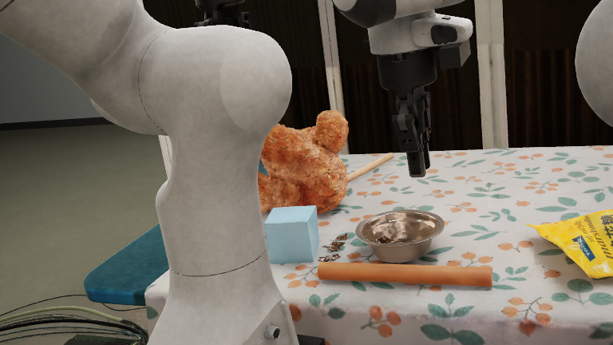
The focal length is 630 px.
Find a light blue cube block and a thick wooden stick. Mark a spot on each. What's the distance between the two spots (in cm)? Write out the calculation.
Light blue cube block: pixel (291, 241), depth ~ 98.2 cm
Thick wooden stick: pixel (352, 275), depth ~ 89.8 cm
Offset across the image ~ 9.6 cm
Depth offset = 98.2 - 89.8 = 8.4 cm
Total distance = sqrt(offset across the image**2 + depth offset**2) = sqrt(9.6**2 + 8.4**2) = 12.8 cm
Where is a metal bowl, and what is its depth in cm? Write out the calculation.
Location: (426, 229)
Edges: (360, 240), (442, 231)
Apparent size = sqrt((442 - 360)**2 + (240 - 231)**2) = 82 px
Actual size ~ 12.0 cm
Depth = focal length * actual size / apparent size = 630 * 12.0 / 82 = 92.2 cm
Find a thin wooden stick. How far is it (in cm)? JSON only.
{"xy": [386, 158], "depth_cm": 143.3}
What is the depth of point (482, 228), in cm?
102.2
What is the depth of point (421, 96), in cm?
85.7
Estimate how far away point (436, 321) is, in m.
0.806
